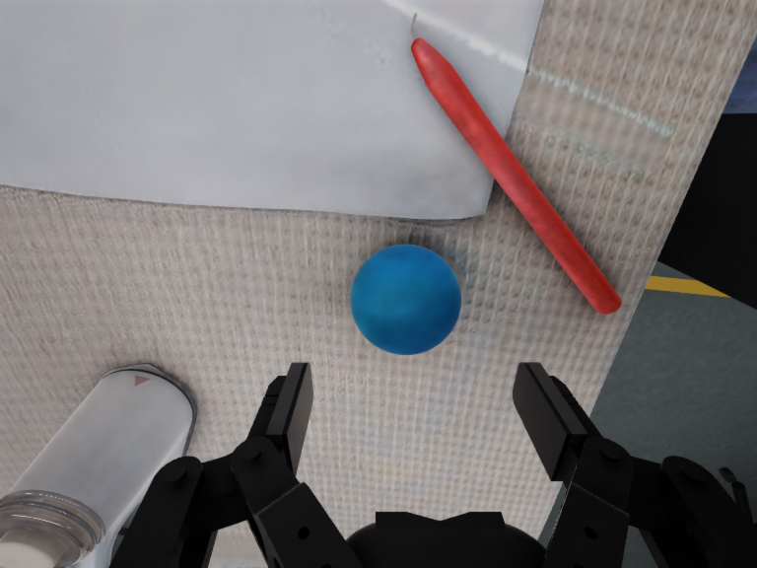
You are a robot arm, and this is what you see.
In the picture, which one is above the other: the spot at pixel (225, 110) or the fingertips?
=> the spot at pixel (225, 110)
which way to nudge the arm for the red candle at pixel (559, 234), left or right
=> right
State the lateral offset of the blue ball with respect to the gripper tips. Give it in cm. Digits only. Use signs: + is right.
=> -0.4
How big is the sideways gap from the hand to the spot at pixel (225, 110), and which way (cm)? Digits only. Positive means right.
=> -9.5
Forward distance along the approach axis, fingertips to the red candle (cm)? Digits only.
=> 7.2
